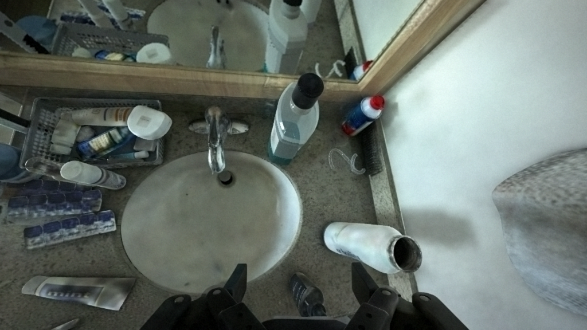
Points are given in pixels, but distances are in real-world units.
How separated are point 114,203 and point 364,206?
2.075 ft

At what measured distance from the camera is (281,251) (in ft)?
1.668

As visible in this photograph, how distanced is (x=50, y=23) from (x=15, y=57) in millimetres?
131

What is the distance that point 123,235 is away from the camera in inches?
16.78

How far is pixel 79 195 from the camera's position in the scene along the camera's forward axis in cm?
39.6

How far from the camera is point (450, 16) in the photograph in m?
0.315

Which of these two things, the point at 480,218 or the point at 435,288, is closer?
the point at 480,218

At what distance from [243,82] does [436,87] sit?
1.355 feet

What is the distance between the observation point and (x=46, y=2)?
10.00 inches

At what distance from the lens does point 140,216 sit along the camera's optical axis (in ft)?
1.564

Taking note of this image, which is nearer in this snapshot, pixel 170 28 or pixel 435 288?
pixel 170 28

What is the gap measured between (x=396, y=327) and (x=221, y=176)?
601mm

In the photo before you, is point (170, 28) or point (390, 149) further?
point (390, 149)

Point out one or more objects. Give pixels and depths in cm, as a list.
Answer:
- white tall bottle (384, 241): 28.8 cm
- tap (216, 117): 41.0 cm
- white tube (85, 115): 41.0 cm

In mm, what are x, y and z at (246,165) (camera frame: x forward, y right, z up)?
(635, -159, -3)

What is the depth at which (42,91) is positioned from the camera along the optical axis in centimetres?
39.4

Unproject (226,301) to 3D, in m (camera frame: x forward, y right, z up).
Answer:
(0.102, -0.037, -0.074)

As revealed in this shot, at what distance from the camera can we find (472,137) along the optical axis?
329 mm
